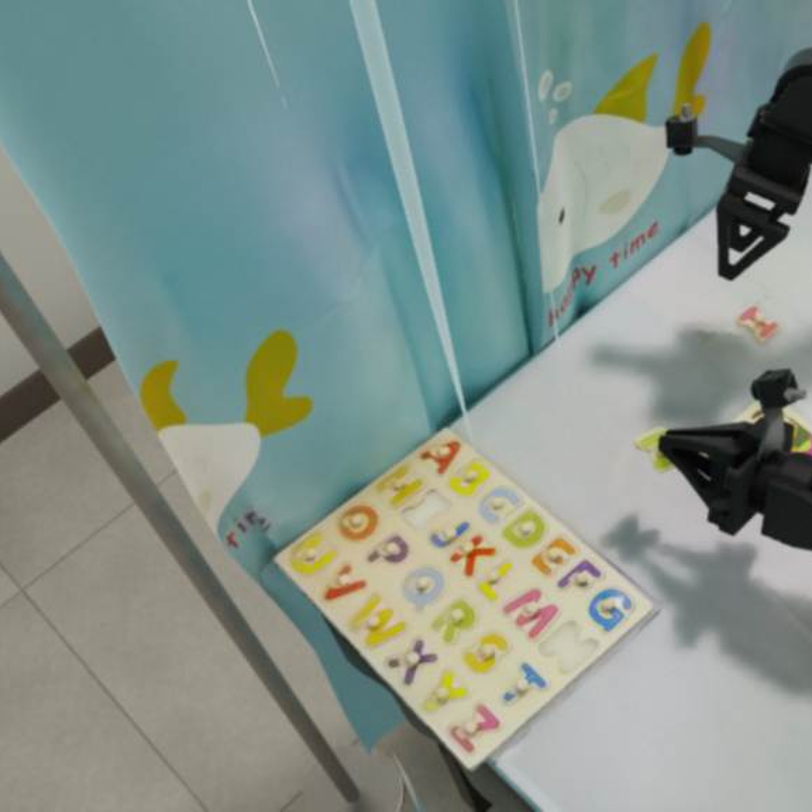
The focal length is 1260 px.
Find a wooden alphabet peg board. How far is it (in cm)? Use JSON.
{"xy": [577, 647], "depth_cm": 113.4}
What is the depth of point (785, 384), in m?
1.021
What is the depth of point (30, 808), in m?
1.856
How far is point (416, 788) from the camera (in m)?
1.829
